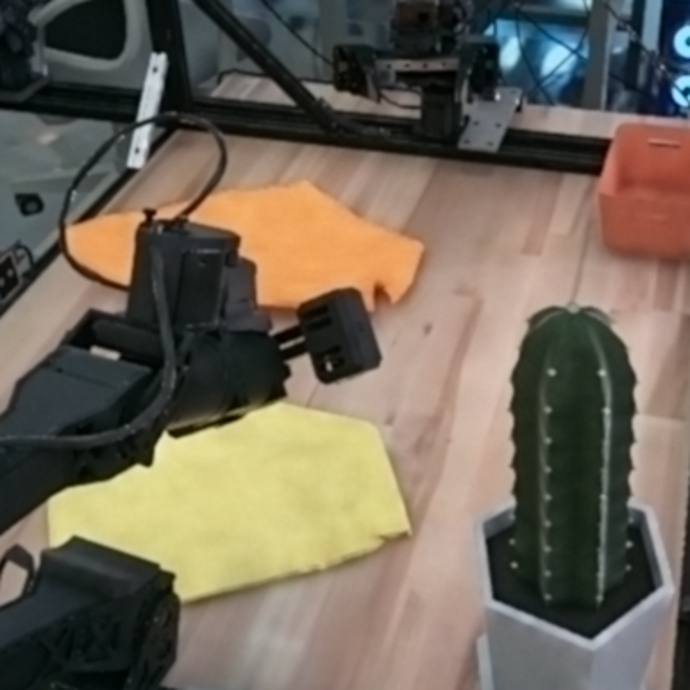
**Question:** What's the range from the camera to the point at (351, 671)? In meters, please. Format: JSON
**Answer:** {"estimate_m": 0.852}

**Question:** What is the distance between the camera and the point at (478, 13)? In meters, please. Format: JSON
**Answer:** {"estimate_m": 1.447}

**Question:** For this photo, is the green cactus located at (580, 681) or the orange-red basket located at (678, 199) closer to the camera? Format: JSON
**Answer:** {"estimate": "green cactus"}

